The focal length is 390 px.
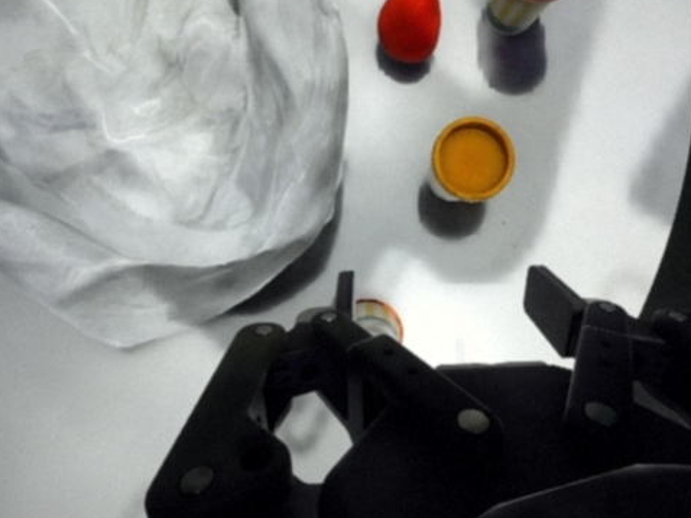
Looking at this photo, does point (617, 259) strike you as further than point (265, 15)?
Yes

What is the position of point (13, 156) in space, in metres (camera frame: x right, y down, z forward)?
(-0.217, -0.069, 0.283)

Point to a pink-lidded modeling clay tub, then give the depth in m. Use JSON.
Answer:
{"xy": [500, 2], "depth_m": 0.252}

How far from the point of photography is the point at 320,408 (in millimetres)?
290

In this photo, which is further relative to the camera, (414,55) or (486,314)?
(486,314)

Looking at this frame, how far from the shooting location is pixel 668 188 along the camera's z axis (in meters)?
0.279

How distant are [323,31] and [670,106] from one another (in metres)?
0.275

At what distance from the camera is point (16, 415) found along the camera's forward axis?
0.297 m

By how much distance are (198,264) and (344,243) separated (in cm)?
9.7

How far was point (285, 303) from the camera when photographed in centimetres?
29.0

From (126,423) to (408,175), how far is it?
264 millimetres

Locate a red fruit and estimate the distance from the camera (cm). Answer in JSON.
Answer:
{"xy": [401, 10], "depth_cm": 23.8}

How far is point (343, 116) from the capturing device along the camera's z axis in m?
0.216

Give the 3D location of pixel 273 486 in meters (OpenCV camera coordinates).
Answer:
(-0.012, 0.040, 0.072)

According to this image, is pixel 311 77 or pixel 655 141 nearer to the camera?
pixel 311 77

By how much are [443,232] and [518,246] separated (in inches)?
2.30

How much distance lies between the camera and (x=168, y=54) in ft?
0.915

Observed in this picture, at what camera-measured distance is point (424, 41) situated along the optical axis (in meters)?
0.249

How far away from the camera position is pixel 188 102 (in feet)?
0.937
